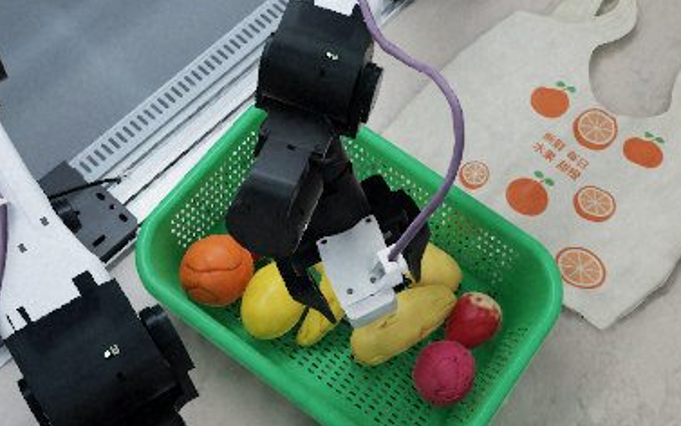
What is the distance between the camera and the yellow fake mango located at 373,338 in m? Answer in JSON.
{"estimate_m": 0.902}

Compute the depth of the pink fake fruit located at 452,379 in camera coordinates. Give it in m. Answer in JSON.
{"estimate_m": 0.872}

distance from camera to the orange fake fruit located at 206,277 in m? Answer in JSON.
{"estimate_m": 0.891}

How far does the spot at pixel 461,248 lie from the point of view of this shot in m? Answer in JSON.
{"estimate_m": 0.953}

